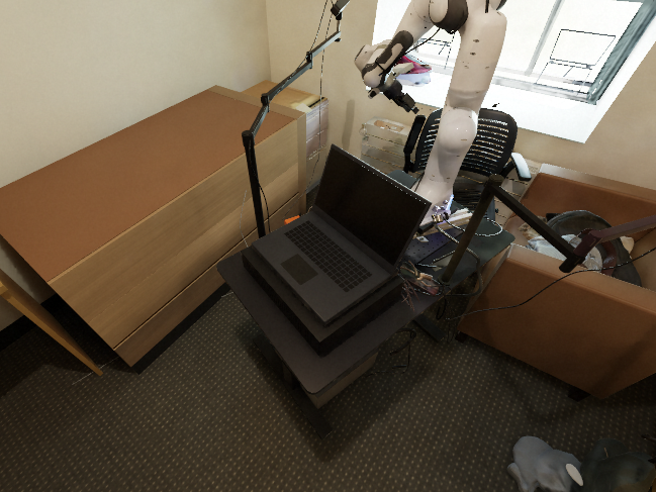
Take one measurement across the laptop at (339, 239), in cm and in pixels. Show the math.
Real size ≈ 44.3 cm
Opposite edges: (295, 294), (390, 177)
Size in pixels = √((390 − 295)² + (294 − 177)²) = 151 px
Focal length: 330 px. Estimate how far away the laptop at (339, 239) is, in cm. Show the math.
Distance from the camera = focal length × real size ÷ size in pixels = 330 × 44.3 ÷ 151 = 96.8 cm
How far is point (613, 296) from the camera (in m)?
1.13
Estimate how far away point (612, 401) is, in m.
1.54
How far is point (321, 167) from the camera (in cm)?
262.5
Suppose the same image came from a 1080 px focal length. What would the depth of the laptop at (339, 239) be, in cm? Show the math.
Distance from the camera = focal length × real size ÷ size in pixels = 1080 × 44.3 ÷ 151 = 316.8 cm
